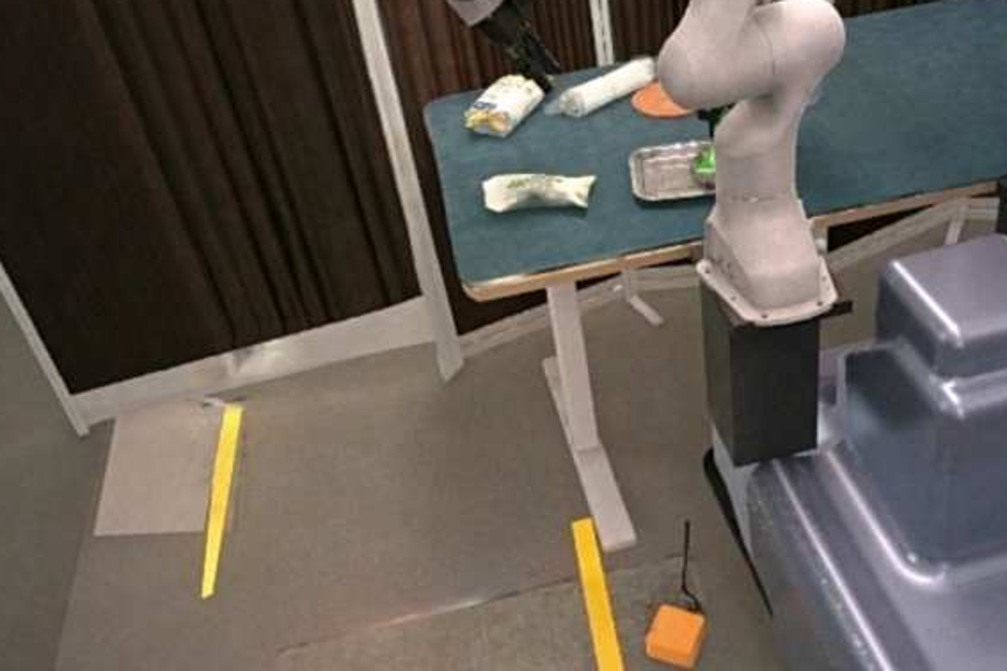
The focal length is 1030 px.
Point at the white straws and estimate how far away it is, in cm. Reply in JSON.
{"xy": [610, 87], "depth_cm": 202.9}
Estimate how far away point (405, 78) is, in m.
2.152
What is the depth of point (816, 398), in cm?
160.7
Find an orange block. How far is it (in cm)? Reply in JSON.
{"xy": [688, 629], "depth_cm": 182.5}
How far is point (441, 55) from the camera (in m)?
2.166
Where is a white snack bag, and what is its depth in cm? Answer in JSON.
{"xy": [519, 187], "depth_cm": 173.4}
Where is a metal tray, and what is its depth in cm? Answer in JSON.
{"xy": [658, 162], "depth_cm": 183.0}
